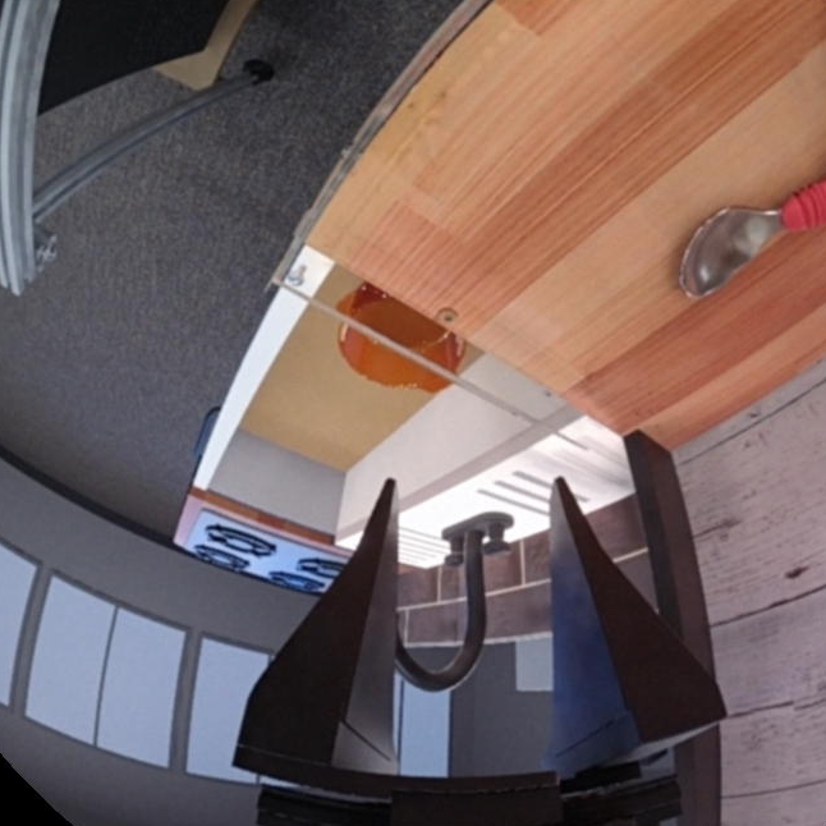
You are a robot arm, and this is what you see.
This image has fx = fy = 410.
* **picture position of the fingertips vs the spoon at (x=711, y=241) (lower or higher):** Lower.
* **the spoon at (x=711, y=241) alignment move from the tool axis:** Right by 9 centimetres / up by 7 centimetres.
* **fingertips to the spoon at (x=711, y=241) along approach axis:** 5 centimetres.
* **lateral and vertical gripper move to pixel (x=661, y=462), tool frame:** Right by 12 centimetres / down by 7 centimetres.
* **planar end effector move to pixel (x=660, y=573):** Right by 10 centimetres / down by 9 centimetres.
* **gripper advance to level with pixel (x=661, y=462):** 8 centimetres.
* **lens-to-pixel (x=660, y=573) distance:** 17 centimetres.
